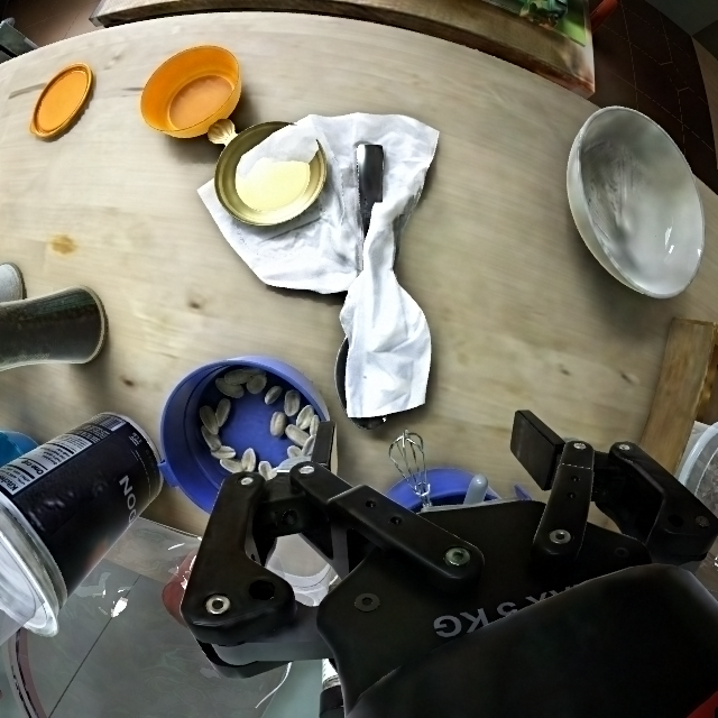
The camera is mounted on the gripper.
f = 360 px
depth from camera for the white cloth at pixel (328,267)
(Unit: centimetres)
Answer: About 21.9 cm from the camera.
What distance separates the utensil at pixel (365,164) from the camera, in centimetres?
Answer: Close to 20.5 cm.
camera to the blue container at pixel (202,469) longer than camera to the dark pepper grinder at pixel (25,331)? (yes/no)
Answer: Yes
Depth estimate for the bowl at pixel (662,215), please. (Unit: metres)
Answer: 0.207 m, roughly.
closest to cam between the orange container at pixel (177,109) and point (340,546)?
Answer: Point (340,546) is closer.
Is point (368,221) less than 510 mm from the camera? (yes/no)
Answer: Yes
